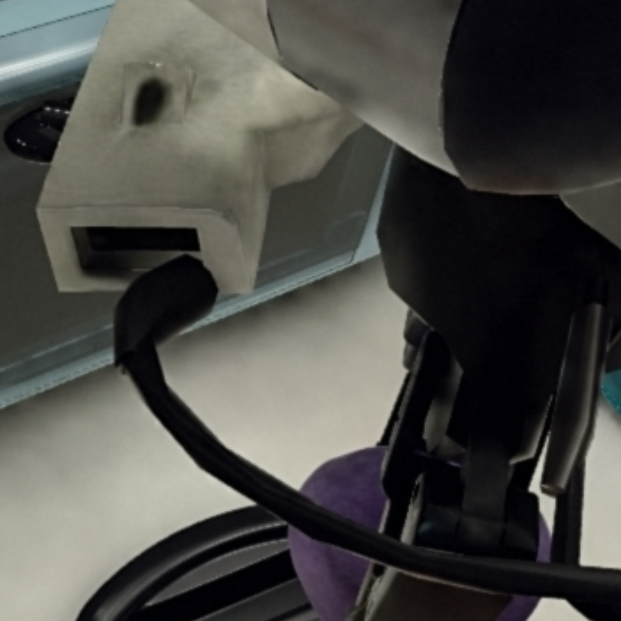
what is distance of point (340, 18) to the camera
Report lengths in centimeters. Just the number.
18.3

How far is point (533, 379) from me, looking through this camera (centimeters)? Just the number.
34.6

Which is the closer of the two, point (547, 421) or point (114, 441)?
point (547, 421)

Is point (542, 575) nearer than 10 cm to the camera or not?
Nope

What is the distance between the camera and point (391, 489) (centimeters)? Just the number.
39.0

How far into the scene is point (519, 545), counting from the camera (centimeters)? Just the number.
34.2

Please give distance of point (391, 489) from point (519, 545). Report lengths in centimeters. Just the number.
5.4

Checking: how far is point (533, 379) from point (340, 18) (centimeters)? Just the number.
17.6

